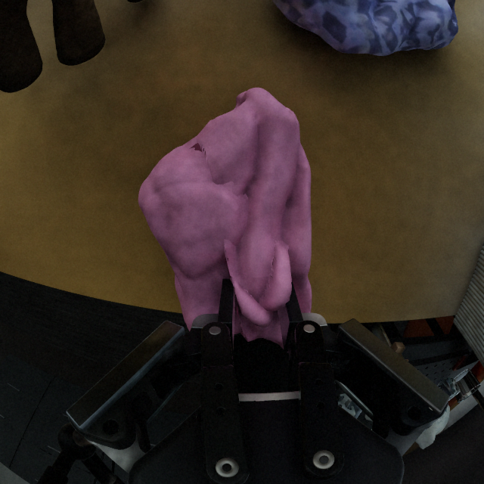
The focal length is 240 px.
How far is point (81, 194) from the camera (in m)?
0.180
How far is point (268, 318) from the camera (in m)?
0.118
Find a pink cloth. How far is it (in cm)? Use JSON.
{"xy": [215, 203], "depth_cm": 10.7}
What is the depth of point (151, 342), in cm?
8.2
